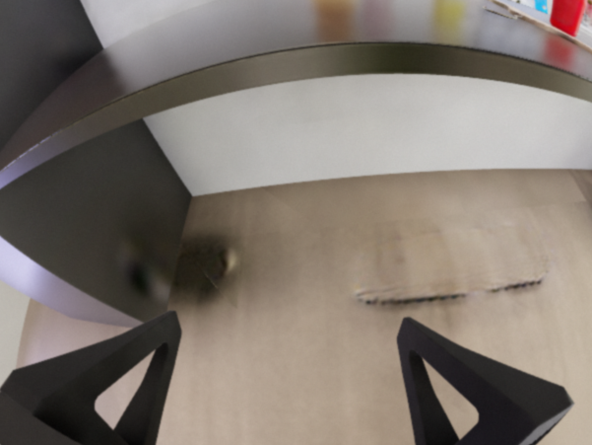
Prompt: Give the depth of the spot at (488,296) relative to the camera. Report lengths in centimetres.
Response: 69.7 cm

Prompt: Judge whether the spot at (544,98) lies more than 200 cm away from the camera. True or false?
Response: false

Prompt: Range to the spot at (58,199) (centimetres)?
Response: 44.6 cm

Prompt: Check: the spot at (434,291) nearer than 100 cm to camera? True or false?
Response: true

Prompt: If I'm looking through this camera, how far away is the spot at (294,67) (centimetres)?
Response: 14.4 cm

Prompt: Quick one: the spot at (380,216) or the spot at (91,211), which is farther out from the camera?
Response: the spot at (380,216)

